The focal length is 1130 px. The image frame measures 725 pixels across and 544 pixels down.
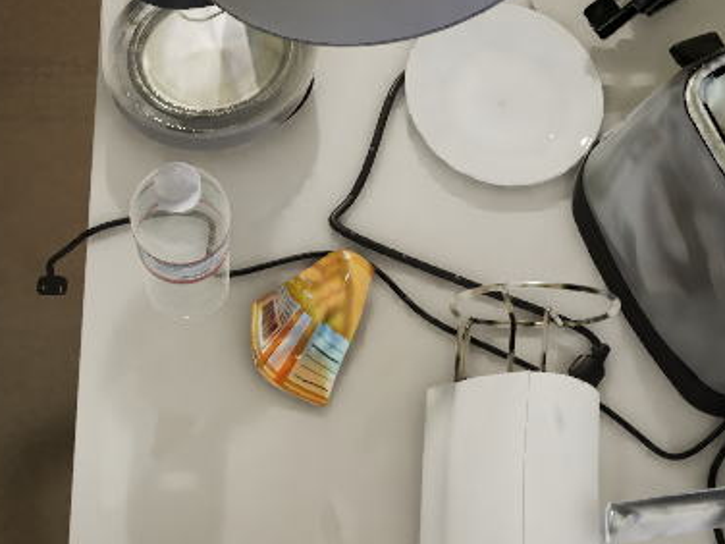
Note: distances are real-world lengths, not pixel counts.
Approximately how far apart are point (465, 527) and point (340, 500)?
118 millimetres

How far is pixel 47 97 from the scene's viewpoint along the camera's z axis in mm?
1733

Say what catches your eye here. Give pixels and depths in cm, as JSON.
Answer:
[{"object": "clear water bottle", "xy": [193, 278], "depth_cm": 76.8}, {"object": "white plate", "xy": [498, 81], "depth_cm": 96.3}, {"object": "orange bag", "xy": [295, 350], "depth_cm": 85.4}]

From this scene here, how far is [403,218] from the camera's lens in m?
0.915

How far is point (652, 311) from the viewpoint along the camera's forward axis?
0.872m

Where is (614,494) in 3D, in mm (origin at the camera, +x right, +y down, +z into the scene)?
(192, 170, 856)

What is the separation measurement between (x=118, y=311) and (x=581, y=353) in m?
0.361

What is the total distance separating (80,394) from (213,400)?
0.097m

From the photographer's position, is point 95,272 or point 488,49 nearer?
point 95,272

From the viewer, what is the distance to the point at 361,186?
914 millimetres

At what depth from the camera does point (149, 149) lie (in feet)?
2.990

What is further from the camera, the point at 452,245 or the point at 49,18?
the point at 49,18

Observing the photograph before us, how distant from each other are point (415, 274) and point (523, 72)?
211 mm

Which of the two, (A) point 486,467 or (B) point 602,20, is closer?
(A) point 486,467

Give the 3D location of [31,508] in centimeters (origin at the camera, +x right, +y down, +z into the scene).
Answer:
(-44.1, 31.5, 152.8)

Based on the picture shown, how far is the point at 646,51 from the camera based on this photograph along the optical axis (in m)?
0.993

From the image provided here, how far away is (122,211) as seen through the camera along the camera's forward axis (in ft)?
2.923

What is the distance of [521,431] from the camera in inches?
29.75
